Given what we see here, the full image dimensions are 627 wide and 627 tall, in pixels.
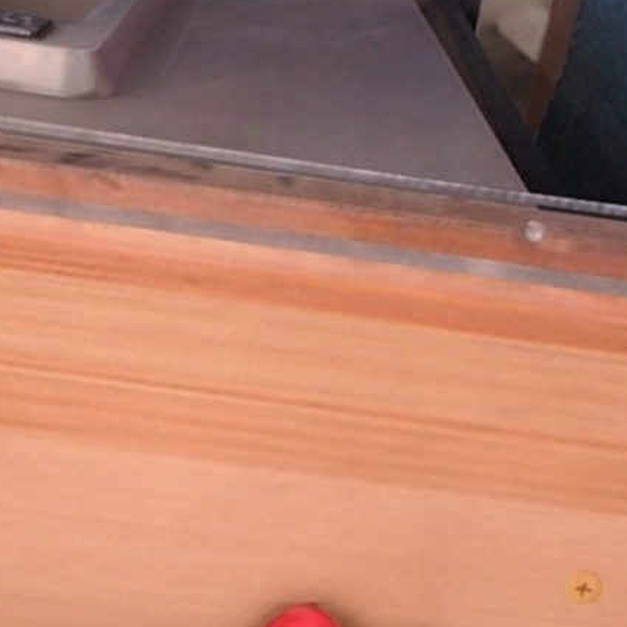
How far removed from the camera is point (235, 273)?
0.586ft

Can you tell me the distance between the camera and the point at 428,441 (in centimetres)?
19.1

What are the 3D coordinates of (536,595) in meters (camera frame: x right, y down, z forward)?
(0.040, 0.050, 0.204)

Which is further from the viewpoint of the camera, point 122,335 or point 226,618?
point 226,618

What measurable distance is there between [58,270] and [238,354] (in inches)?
1.24

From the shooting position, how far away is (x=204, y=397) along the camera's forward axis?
188 millimetres

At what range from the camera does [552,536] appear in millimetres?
199

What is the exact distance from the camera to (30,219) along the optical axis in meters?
0.175

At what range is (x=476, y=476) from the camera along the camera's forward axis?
194 millimetres

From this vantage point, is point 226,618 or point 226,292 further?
point 226,618

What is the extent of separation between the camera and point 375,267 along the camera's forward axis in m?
0.178

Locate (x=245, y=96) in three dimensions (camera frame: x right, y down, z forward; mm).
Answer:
(-19, -60, 314)

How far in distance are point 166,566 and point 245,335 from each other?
4.7cm

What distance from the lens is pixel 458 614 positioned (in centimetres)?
20.6

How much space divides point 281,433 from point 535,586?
5.4 cm

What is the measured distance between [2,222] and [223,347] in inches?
1.57

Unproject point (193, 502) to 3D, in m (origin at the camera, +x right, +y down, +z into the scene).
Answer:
(-0.021, 0.032, 0.197)

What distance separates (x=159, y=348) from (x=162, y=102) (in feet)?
0.419

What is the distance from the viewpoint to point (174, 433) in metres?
0.191

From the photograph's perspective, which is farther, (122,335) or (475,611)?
(475,611)
